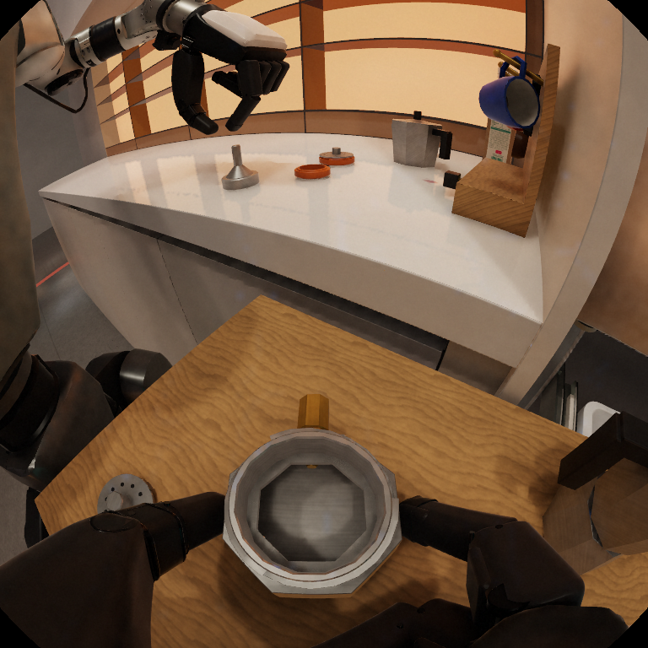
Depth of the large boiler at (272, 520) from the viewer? 12.2 centimeters
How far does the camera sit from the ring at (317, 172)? 31.5 centimeters
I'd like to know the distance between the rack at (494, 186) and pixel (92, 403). 42.8 centimeters
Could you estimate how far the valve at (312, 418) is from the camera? 12.6 centimeters
